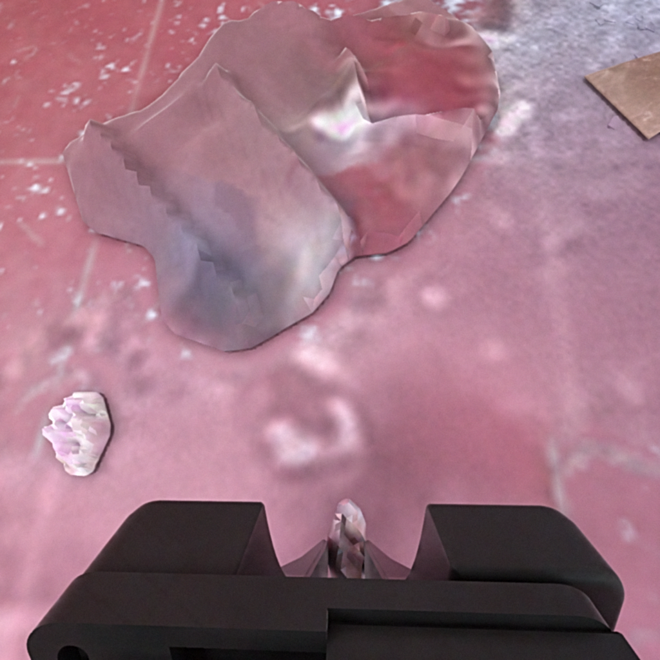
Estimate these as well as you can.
Can you measure the spot at column 271, row 571 to the spot at column 371, row 624? (Unit: centimeters) Digits only.

2.5

How big is the depth gap between the spot at column 361, row 96 and the spot at column 271, row 571? (Unit: centimeters) Digits only.

18.4

How far is the spot at column 255, row 26 from me, looking through this camera? (Unit: centimeters) Digits only.

25.6

In terms of depth, which comes first from the camera: the spot at column 371, row 624 or the spot at column 207, row 296?

spot at column 371, row 624

Guess how far the spot at column 244, row 28 is from the lens. (Unit: centimeters) Digits only.

25.8

